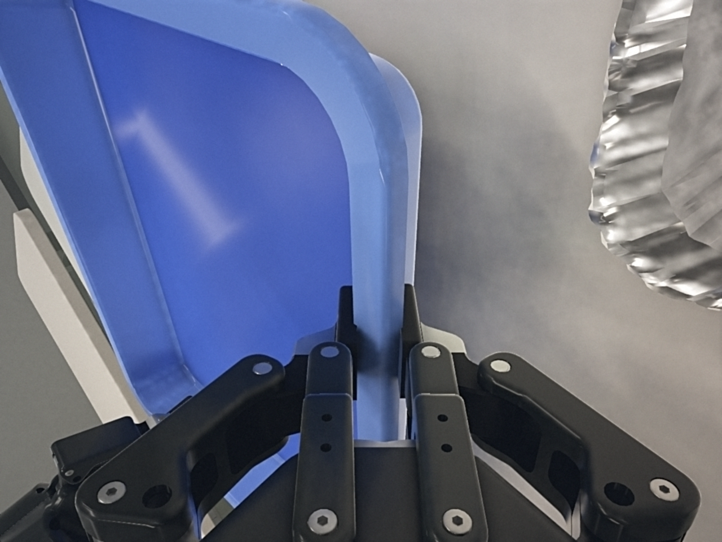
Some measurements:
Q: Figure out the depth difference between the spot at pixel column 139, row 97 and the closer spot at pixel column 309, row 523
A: 197mm
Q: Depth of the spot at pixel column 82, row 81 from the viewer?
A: 329mm
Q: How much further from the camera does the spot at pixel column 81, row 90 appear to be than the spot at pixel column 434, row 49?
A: 143mm
